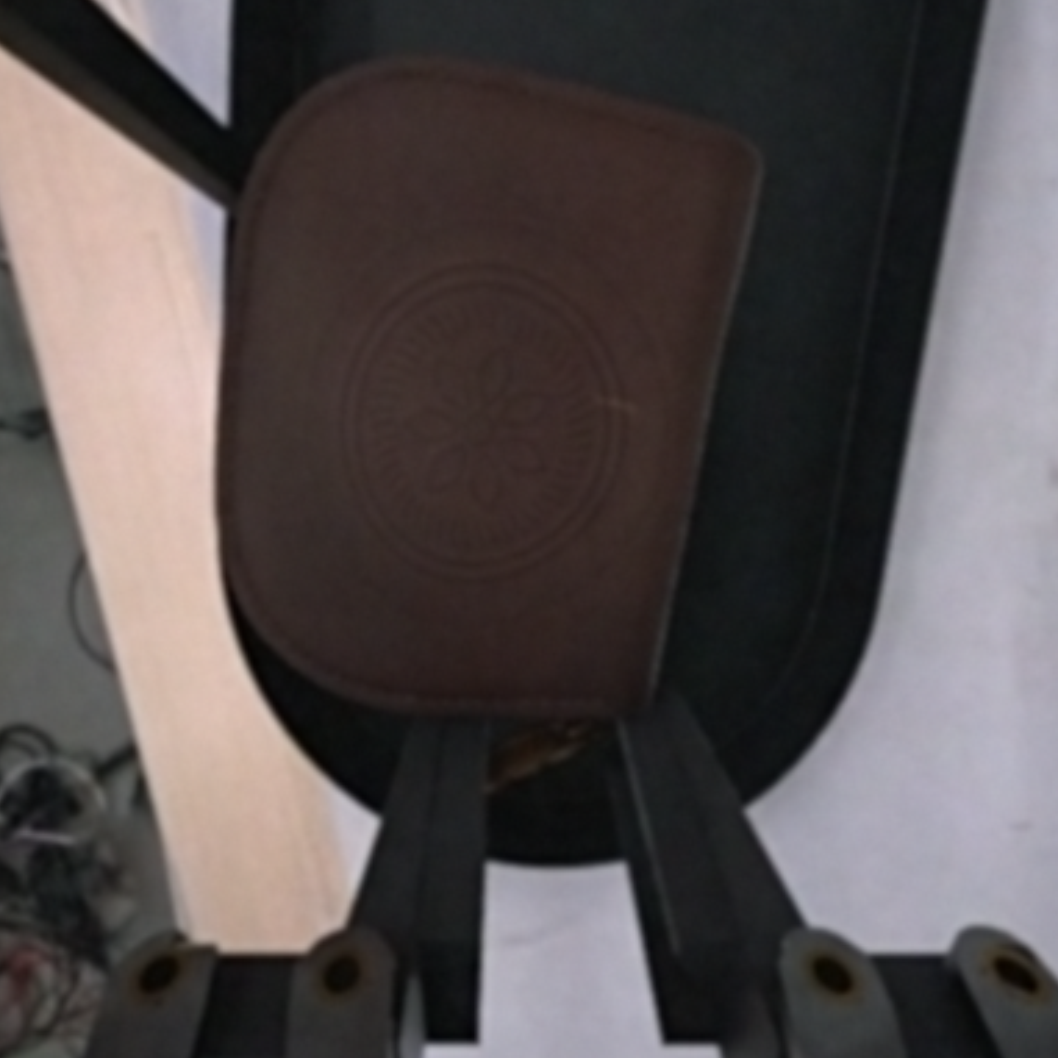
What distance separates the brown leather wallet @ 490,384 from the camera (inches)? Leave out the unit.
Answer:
3.9
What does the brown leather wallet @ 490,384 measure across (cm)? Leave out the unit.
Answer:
8.4
